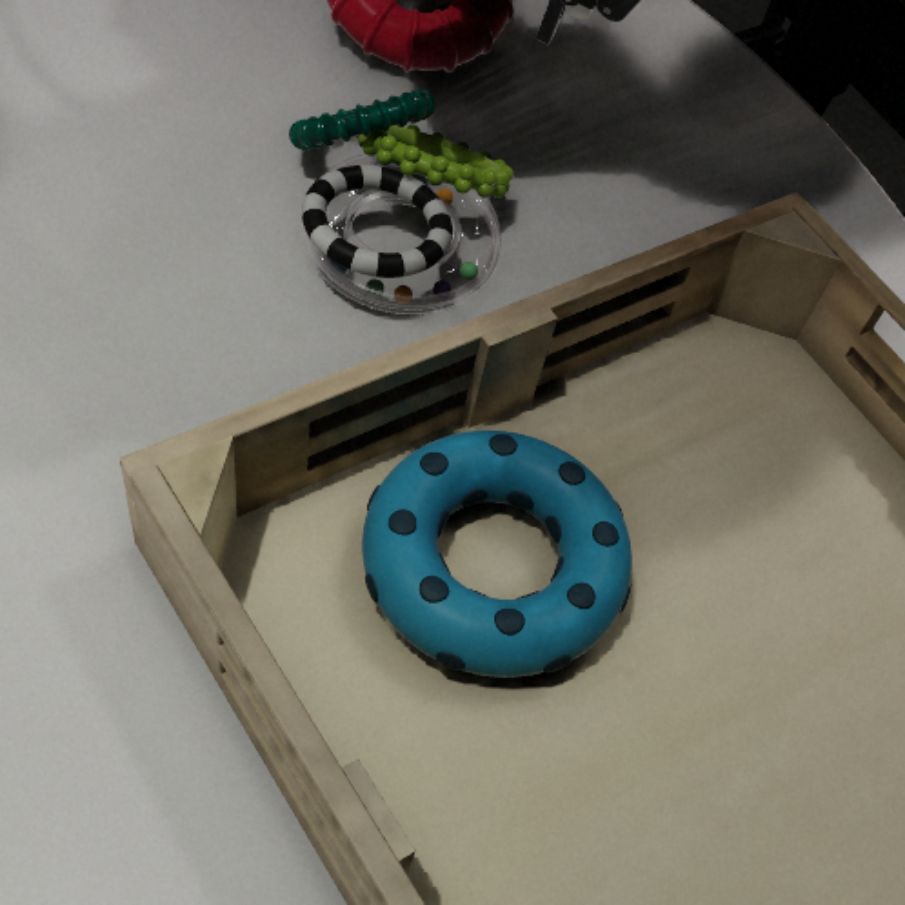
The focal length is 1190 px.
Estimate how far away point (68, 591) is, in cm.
40.1
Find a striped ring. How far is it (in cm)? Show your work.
Pixel: (315, 220)
Edges: (303, 221), (452, 221)
Size in pixels = 452 - 303 = 149 px
True size ≈ 6.0 cm
Depth = focal length · true size / size in pixels = 1190 · 6.0 / 149 = 47.9 cm
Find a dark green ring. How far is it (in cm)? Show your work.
Pixel: (329, 126)
Edges: (289, 138), (433, 102)
Size in pixels = √((433 - 289)² + (138 - 102)²) = 148 px
True size ≈ 6.3 cm
Depth = focal length · true size / size in pixels = 1190 · 6.3 / 148 = 50.7 cm
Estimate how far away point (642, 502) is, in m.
0.465
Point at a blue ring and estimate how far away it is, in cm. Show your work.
Pixel: (437, 491)
Edges: (361, 554), (632, 554)
Size in pixels = 632 - 361 = 271 px
True size ≈ 9.5 cm
Depth = focal length · true size / size in pixels = 1190 · 9.5 / 271 = 41.7 cm
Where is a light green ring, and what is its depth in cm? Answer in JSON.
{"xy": [429, 162], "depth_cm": 48.7}
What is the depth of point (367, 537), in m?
0.409
